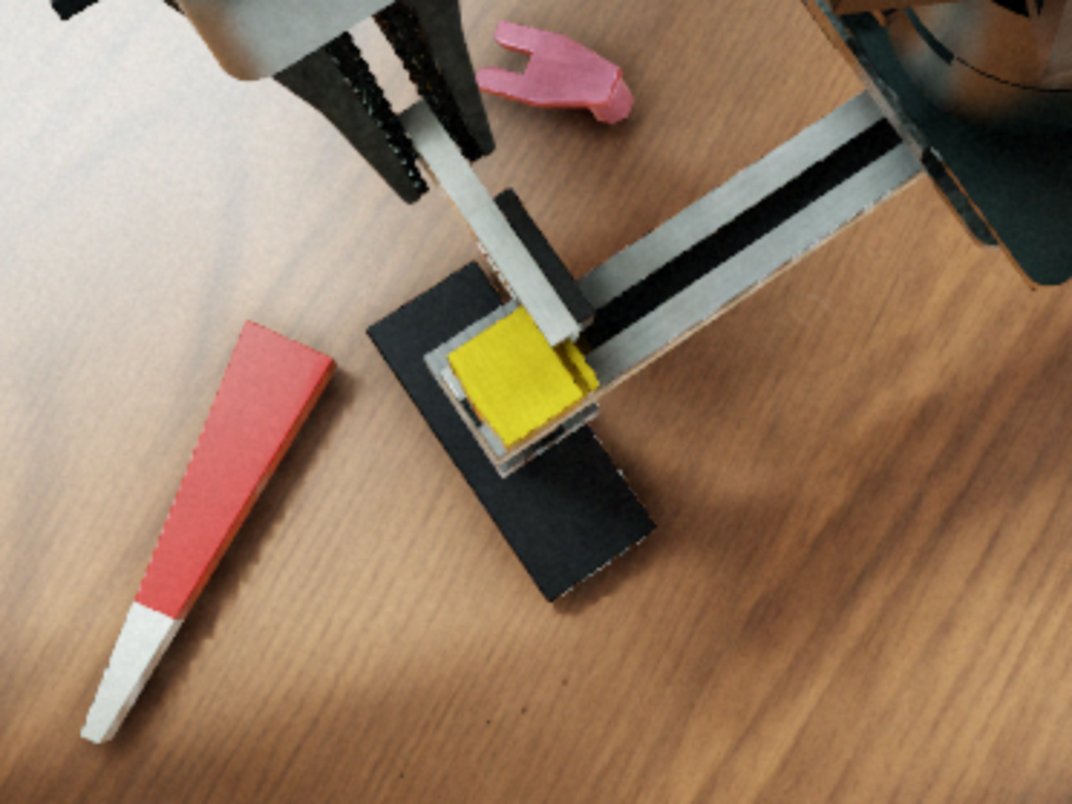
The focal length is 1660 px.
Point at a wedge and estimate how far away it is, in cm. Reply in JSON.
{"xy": [234, 456], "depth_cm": 48.9}
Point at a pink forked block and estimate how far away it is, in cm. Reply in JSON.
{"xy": [551, 61], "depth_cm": 52.0}
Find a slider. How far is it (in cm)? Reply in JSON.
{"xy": [525, 402], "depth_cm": 35.9}
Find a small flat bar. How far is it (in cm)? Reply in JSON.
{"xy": [525, 280], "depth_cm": 36.3}
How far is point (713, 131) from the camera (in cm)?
53.6
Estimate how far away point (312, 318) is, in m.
0.51
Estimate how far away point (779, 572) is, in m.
0.52
